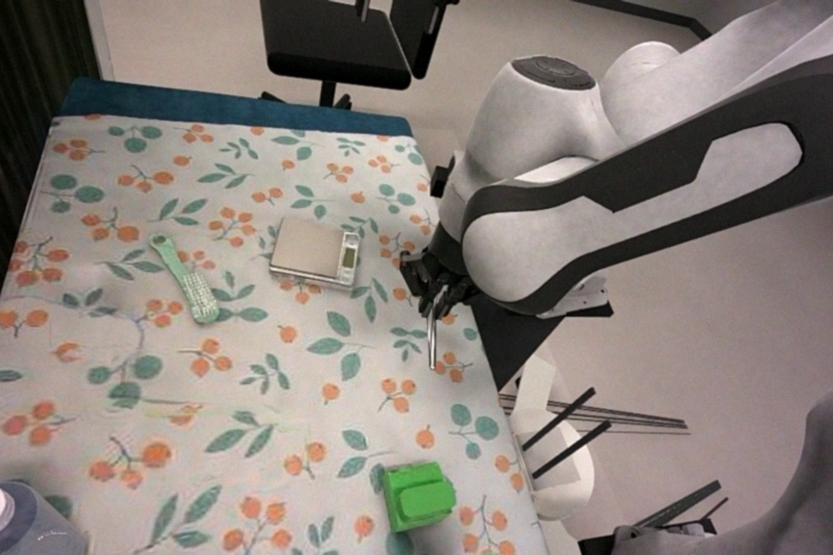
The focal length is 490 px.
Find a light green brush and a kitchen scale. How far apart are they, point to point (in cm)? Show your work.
Light green brush: at (202, 308), depth: about 61.6 cm
Kitchen scale: at (299, 252), depth: about 72.1 cm
Difference across the image: about 11.9 cm
Depth difference = 72.1 - 61.6 = 10.5 cm
Total distance = sqrt(difference across the image^2 + depth difference^2) = sqrt(11.9^2 + 10.5^2) = 15.9 cm
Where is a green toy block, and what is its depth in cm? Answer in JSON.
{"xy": [411, 501], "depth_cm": 51.3}
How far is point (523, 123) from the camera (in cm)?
38.4
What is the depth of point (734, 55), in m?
0.50
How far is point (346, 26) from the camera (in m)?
1.68
